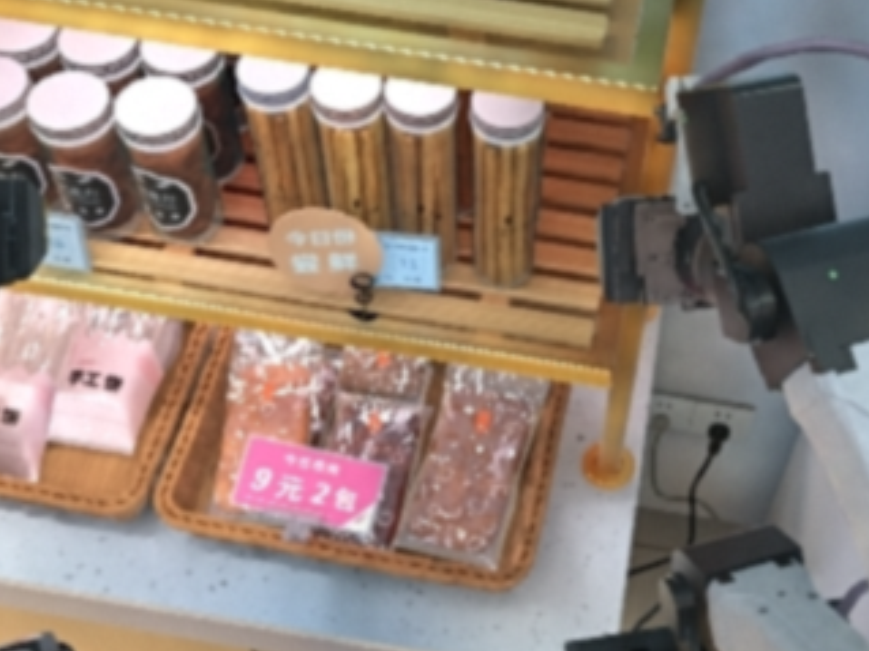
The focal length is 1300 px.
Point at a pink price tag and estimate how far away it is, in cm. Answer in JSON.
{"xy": [322, 491], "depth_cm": 128.6}
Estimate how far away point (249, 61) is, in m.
0.974
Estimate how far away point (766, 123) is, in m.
0.616
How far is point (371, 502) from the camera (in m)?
1.283
